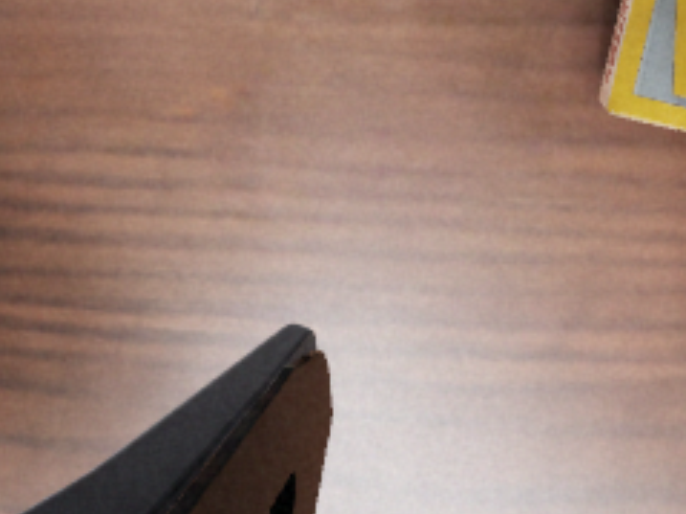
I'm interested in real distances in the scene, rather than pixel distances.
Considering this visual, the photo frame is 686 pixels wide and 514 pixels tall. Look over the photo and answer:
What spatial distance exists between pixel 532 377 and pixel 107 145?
9.8 centimetres

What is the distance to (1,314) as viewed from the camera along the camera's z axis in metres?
0.199

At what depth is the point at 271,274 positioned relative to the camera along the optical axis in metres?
0.183

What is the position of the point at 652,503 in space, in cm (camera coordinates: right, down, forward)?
(6.5, 5.2, 17.5)

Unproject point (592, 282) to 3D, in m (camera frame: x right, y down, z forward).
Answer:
(0.051, 0.006, 0.167)

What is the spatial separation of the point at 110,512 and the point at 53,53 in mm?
139

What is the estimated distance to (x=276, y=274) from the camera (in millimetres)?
183

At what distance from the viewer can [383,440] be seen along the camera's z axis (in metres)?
0.186

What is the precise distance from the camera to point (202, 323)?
0.189 metres

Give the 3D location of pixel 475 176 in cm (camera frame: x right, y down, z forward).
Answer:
(2.7, -1.6, 16.8)

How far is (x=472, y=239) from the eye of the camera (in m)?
0.171

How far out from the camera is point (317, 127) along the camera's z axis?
173mm

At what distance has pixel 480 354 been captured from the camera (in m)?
0.177

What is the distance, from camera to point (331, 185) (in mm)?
176

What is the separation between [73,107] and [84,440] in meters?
0.070
